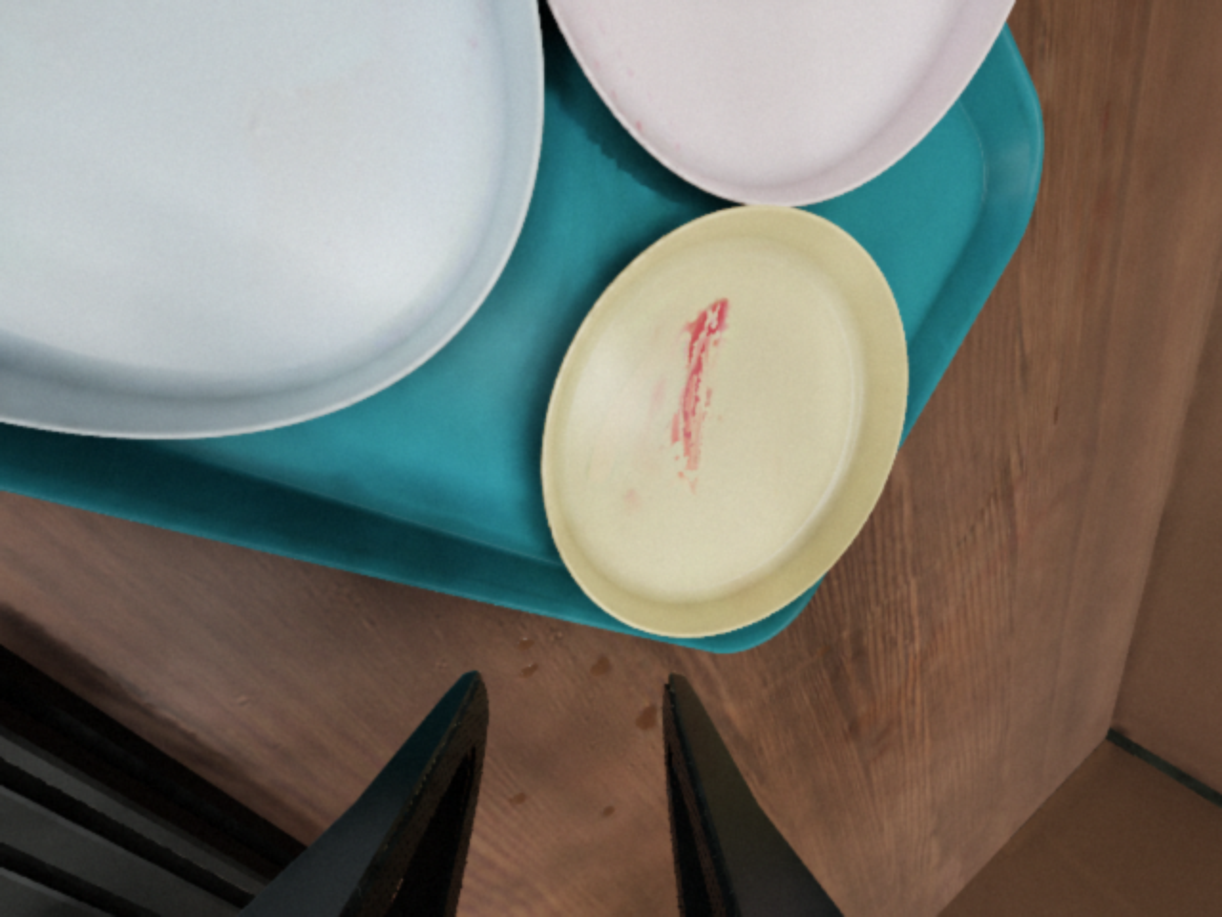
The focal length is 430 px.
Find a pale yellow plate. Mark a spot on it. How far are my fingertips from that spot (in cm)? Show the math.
Where the fingertips would meet: pixel (575, 691), depth: about 10.1 cm
Pale yellow plate: pixel (760, 472), depth: about 21.2 cm
Ahead = object depth - fingertip depth = 21.2 - 10.1 = 11.1 cm
Right of the fingertips: about 8.2 cm
Down from the fingertips: about -4.8 cm
Straight-line distance = sqrt(ahead^2 + right^2 + down^2) = sqrt(11.1^2 + 8.2^2 + (-4.8)^2) = 14.6 cm
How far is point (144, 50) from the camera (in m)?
0.100
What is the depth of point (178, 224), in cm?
11.0
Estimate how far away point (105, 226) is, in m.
0.106
